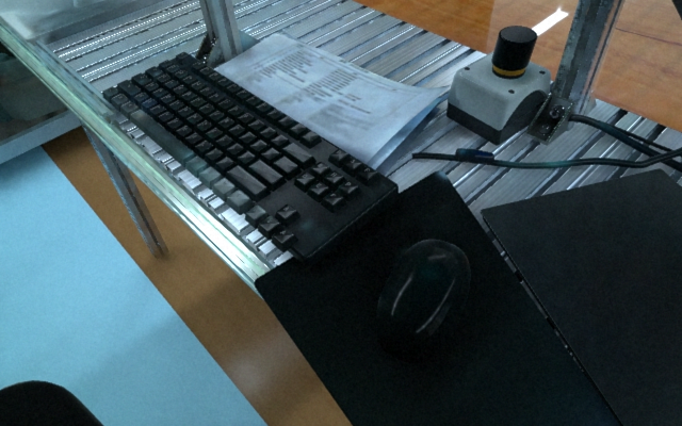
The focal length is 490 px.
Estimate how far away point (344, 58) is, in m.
0.639
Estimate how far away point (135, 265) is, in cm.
136.4
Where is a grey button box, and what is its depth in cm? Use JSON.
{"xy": [503, 108], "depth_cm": 46.9}
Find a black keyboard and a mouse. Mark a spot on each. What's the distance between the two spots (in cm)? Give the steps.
Black keyboard: pixel (215, 117), depth ≈ 51.9 cm
Mouse: pixel (408, 329), depth ≈ 32.7 cm
Gap in the image plane ≈ 25.3 cm
Depth gap = 51.9 - 32.7 = 19.2 cm
Total distance = √(gap in the image plane² + depth gap²) = √(25.3² + 19.2²) = 31.8 cm
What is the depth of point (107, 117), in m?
0.579
